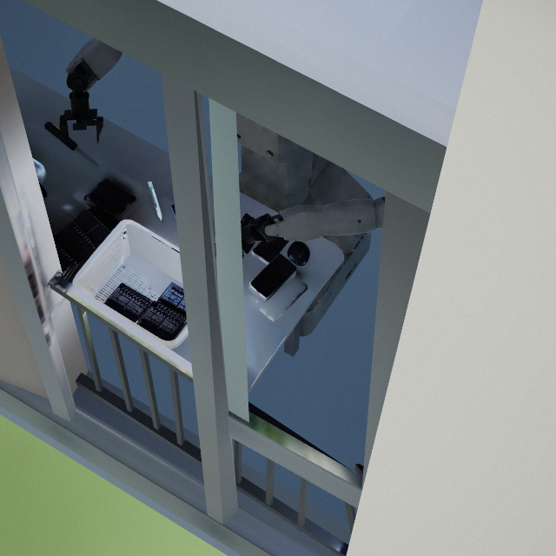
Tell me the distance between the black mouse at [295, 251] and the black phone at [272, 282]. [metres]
Roughly 0.16 m
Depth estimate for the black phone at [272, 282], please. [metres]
Roughly 4.23 m
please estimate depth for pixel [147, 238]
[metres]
Roughly 4.25 m
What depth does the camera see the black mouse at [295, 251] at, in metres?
Roughly 4.32 m
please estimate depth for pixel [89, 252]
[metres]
Roughly 4.24 m
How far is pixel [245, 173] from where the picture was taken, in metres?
Roughly 4.48 m
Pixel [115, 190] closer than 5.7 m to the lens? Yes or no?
Yes
